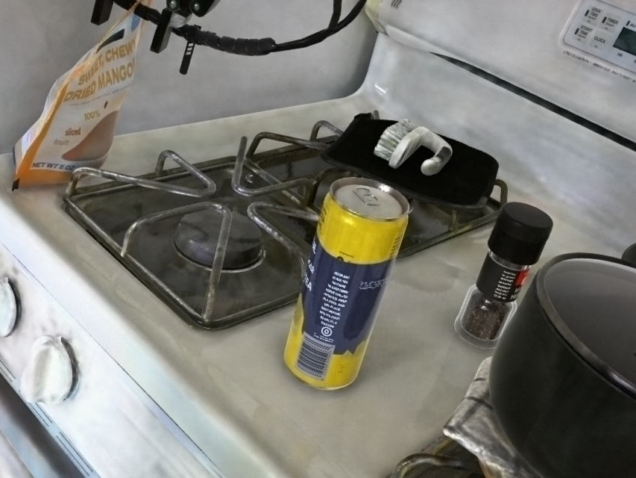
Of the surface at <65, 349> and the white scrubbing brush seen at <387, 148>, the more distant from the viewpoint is the white scrubbing brush seen at <387, 148>.
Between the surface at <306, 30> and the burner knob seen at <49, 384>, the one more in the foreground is the burner knob seen at <49, 384>.
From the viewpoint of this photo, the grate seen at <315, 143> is 85.0 cm away.
